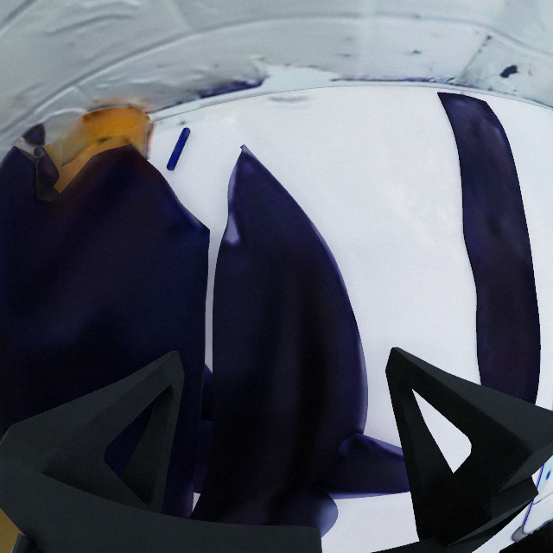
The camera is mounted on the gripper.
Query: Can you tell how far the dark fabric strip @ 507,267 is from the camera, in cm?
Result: 13.7cm.
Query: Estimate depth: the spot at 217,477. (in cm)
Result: 11.2cm.
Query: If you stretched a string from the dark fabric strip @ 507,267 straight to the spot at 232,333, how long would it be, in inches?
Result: 6.7in.
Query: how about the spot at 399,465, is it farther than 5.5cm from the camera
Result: Yes.
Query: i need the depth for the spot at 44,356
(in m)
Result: 0.109m.
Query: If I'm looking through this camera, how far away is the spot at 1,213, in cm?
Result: 11.5cm.
